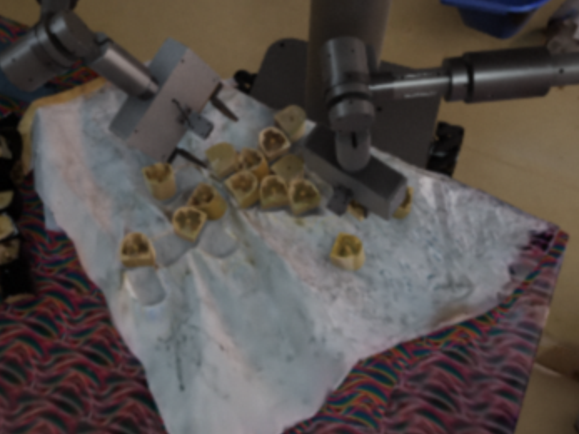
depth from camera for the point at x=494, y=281 106.1cm
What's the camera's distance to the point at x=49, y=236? 109.6cm
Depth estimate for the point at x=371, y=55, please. 78.0cm
